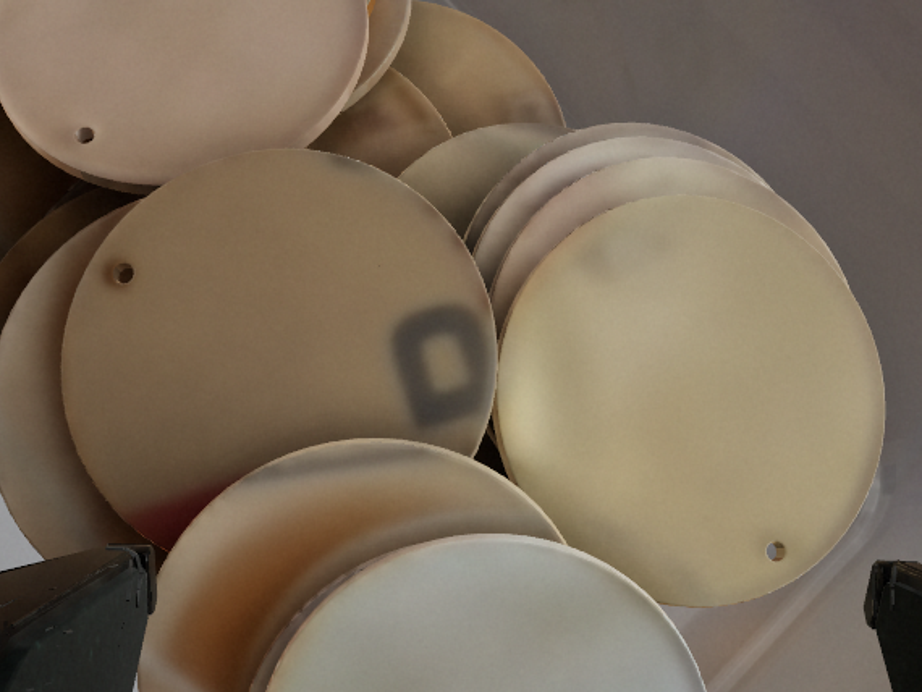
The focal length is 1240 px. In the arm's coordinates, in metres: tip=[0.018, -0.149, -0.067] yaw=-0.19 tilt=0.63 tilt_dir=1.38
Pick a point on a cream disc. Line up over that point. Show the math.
Cream disc: pixel (652, 453)
Going straight down, the gripper lands at: (496, 591)
Error right in the picture ≈ 0.018 m
Error up in the picture ≈ 0.016 m
Picture right, in the arm's axes = (cos(yaw), sin(yaw)) = (cos(-0.19), sin(-0.19)) = (0.982, -0.189)
Picture up, in the arm's axes = (-sin(yaw), cos(yaw)) = (0.189, 0.982)
Move = error right * picture right + error up * picture up = 0.018 * (0.982, -0.189) + 0.016 * (0.189, 0.982) = (0.021, 0.012) m
Target = tip + move = (0.018, -0.149) + (0.021, 0.012) = (0.039, -0.137) m
Distance to move = sqrt(0.021^2 + 0.012^2) = 0.024 m
Already lined up (within 0.02 m)? 0.024 >= 0.02, so no
